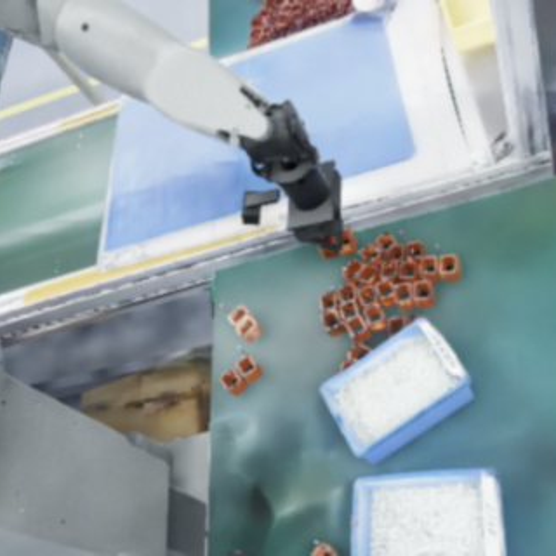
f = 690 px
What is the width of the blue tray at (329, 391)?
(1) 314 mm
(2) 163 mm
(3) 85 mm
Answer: (2) 163 mm
